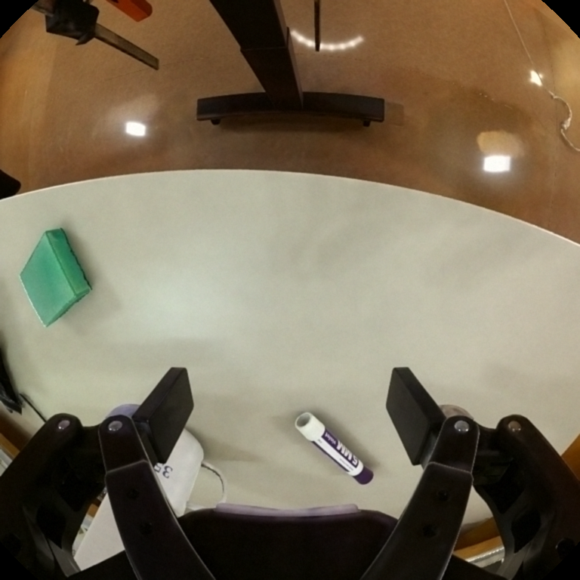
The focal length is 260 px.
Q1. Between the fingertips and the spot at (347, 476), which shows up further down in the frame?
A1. the spot at (347, 476)

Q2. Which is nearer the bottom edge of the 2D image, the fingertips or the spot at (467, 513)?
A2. the spot at (467, 513)

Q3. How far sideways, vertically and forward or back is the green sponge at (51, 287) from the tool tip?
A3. 20 centimeters to the left, 3 centimeters up, 5 centimeters forward

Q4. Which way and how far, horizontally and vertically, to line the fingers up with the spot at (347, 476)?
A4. 6 centimeters to the right, 18 centimeters down

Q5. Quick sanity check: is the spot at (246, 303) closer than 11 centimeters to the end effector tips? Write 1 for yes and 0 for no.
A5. 1

